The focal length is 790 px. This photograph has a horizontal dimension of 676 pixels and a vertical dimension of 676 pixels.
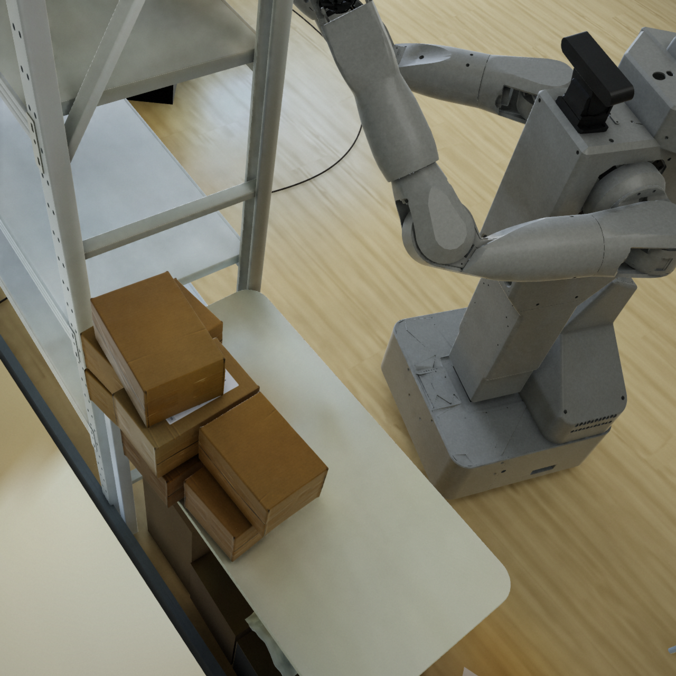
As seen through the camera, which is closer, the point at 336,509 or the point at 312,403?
the point at 336,509

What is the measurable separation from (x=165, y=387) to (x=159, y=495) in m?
0.283

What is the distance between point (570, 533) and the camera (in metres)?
2.242

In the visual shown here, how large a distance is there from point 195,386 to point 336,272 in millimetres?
1562

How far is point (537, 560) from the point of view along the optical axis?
217.8cm

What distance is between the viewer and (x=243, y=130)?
307.1 cm

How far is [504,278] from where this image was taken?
4.548ft

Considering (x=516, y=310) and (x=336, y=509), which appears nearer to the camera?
(x=336, y=509)

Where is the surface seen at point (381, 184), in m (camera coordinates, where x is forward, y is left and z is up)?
(3.007, -0.167, 0.589)

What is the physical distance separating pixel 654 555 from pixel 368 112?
1611 mm

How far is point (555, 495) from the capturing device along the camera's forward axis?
7.578 ft

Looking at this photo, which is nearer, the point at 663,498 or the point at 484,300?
the point at 484,300

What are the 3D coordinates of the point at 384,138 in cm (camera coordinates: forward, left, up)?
(129.6, -7.7, 32.9)

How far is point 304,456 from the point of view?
1.206 metres

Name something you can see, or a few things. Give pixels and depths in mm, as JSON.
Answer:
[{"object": "brown cardboard parcel", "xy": [158, 343], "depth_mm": 1168}]

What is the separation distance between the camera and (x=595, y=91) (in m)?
1.350

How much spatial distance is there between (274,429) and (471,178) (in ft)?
6.988

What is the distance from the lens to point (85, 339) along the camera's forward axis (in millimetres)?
1278
